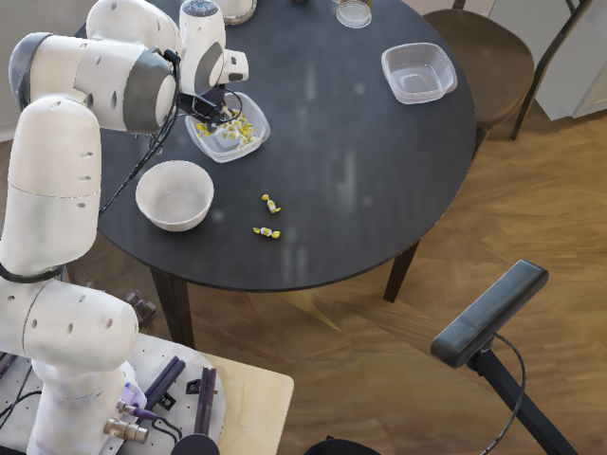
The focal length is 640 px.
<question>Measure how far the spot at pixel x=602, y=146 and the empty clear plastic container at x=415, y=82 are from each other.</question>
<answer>approx. 4.2 feet</answer>
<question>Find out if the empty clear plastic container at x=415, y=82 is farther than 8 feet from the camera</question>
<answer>nope</answer>
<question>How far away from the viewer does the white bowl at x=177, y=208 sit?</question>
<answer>approx. 4.6 feet</answer>
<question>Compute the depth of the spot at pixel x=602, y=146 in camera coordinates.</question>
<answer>approx. 8.4 feet</answer>
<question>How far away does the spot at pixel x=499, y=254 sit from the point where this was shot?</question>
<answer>approx. 7.5 feet</answer>
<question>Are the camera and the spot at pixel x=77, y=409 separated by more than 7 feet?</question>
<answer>nope</answer>
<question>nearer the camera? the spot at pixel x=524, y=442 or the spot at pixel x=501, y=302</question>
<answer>the spot at pixel x=501, y=302</answer>
